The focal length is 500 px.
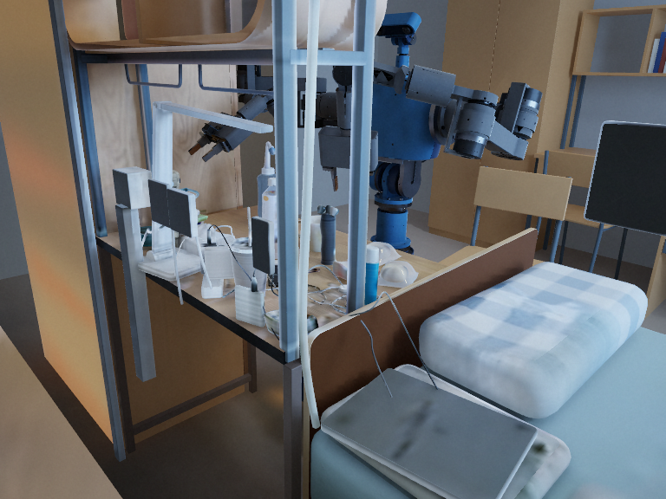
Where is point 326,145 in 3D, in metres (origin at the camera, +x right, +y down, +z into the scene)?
(-0.015, -0.245, 1.184)

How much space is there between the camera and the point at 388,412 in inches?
33.28

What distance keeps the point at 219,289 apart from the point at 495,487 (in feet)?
2.069

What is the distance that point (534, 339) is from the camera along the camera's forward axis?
3.187 ft

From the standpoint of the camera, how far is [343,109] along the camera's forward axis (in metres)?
1.113

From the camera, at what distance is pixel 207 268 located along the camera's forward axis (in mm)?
1070

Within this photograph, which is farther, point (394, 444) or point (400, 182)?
point (400, 182)

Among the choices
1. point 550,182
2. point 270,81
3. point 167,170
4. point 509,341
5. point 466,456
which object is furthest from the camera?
point 550,182

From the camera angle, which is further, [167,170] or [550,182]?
[550,182]

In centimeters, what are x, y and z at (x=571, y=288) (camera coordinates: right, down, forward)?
(56.0, 9.3, 117.9)

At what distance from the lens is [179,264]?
1177 mm

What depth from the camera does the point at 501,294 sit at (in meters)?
1.149

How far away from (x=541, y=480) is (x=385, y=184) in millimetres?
1023

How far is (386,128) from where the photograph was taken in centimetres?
149.2

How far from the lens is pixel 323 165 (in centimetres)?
122.0

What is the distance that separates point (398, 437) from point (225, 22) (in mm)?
887

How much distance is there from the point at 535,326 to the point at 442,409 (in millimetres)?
299
